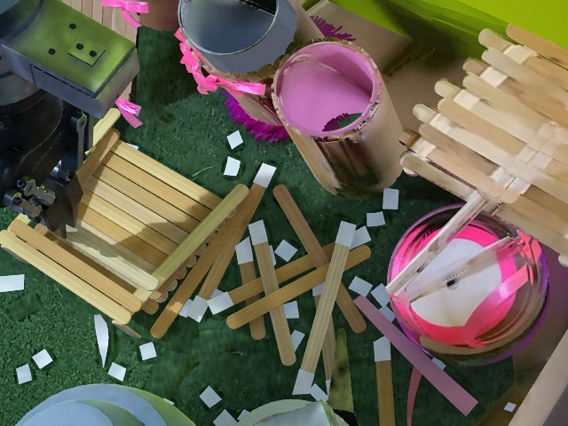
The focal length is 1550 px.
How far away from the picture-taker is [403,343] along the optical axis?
0.980 metres

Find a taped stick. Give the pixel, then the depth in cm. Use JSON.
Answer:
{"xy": [311, 353], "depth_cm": 99.1}

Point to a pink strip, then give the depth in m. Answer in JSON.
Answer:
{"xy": [441, 385], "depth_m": 0.968}

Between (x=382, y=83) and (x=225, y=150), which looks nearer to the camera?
(x=382, y=83)

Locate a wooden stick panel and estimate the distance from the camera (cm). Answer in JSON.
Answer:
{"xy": [490, 114], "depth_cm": 92.3}

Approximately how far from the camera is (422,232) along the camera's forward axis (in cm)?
98.6

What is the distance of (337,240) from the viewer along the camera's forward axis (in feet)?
3.287

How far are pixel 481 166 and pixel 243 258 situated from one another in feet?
0.587

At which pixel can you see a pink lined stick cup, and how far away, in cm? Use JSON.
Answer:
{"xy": [331, 66], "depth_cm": 96.0}

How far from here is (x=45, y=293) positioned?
104.3 cm

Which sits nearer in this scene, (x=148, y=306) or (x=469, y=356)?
(x=469, y=356)

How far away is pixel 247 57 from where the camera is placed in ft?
3.019

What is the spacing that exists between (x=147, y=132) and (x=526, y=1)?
438mm

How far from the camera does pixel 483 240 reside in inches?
38.34

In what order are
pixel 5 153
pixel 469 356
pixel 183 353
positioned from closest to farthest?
1. pixel 5 153
2. pixel 469 356
3. pixel 183 353

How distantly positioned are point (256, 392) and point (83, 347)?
122 mm

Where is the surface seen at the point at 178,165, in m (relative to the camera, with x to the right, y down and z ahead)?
(-0.072, -0.032, 1.052)

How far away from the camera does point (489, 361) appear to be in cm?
96.4

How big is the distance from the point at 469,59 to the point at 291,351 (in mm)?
223

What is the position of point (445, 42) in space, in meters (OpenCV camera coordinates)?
(0.106, -0.113, 1.021)

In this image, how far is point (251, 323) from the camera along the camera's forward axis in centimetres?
100.7
